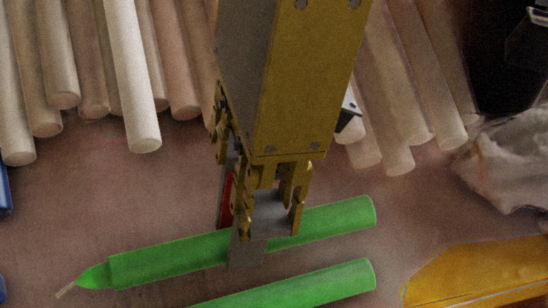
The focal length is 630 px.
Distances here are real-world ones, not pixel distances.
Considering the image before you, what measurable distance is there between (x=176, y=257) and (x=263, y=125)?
0.498 feet

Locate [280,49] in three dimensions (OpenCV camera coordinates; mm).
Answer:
(3, -43, 258)

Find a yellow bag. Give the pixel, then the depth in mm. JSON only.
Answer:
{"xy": [502, 257], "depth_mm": 455}

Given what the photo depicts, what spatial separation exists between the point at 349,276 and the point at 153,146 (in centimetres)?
16.5

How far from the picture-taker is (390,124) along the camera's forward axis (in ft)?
1.545

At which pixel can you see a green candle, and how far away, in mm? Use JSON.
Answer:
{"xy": [204, 248], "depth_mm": 406}

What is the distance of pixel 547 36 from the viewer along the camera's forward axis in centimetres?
43.3

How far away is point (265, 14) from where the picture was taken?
0.857ft

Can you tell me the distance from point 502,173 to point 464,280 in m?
0.081

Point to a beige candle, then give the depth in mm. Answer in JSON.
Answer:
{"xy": [58, 39], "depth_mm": 476}

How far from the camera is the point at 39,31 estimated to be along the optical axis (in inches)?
18.98

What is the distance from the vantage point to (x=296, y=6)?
0.246m

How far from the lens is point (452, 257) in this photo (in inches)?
17.87

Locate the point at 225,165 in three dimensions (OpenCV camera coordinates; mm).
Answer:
(-30, 7, 388)

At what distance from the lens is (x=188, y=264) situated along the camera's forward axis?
0.404 m

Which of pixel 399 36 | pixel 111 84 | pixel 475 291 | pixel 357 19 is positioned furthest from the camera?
pixel 399 36

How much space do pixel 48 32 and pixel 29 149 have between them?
9.3 centimetres

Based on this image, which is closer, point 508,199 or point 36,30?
point 508,199

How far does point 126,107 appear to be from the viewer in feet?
1.469

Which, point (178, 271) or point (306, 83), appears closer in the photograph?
point (306, 83)
